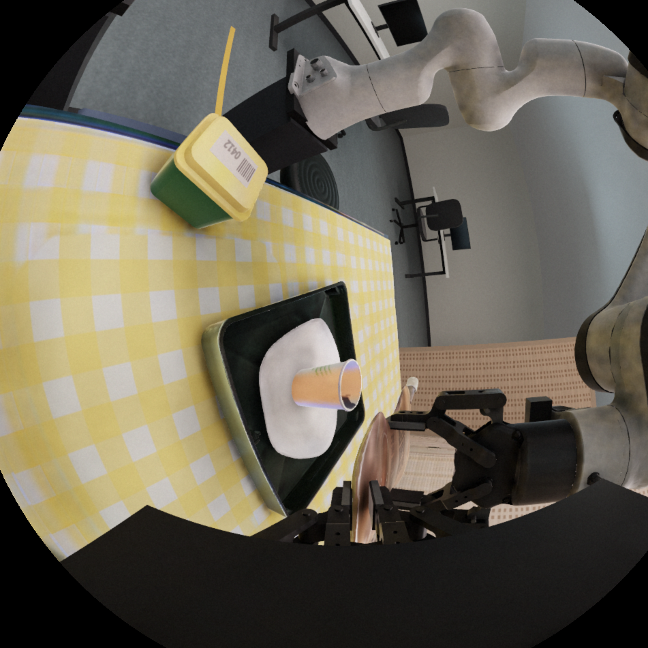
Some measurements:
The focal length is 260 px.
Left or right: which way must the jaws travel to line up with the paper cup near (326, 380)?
To line up with the paper cup near (326, 380), the gripper must shift left.
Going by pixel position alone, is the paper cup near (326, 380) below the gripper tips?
No.
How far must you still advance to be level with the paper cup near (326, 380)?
Measured along the approach axis, the fingertips are short of the paper cup near (326, 380) by 15.8 centimetres.
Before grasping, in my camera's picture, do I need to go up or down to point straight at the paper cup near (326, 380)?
To point right at the paper cup near (326, 380), the image-frame shift for the gripper is up.
